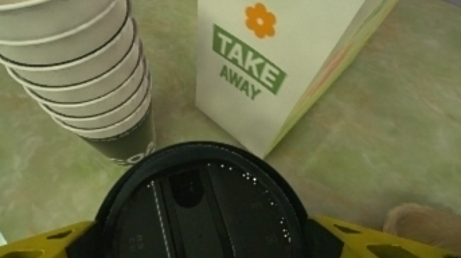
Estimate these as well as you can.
claw tip to the stacked paper cup at [108, 22] distance ... 11 cm
